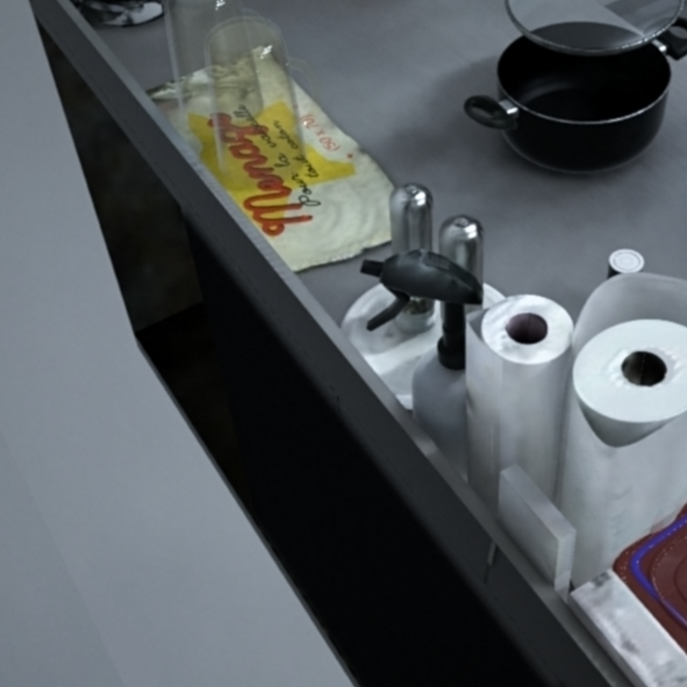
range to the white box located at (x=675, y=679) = 1.0 metres
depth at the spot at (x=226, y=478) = 2.5 metres
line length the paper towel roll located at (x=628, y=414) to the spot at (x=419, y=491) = 0.3 metres
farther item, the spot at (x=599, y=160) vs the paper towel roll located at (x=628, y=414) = the spot at (x=599, y=160)
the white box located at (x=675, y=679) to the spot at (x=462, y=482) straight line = 0.3 metres
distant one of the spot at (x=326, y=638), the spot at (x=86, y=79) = the spot at (x=326, y=638)
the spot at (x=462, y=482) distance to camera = 1.2 metres
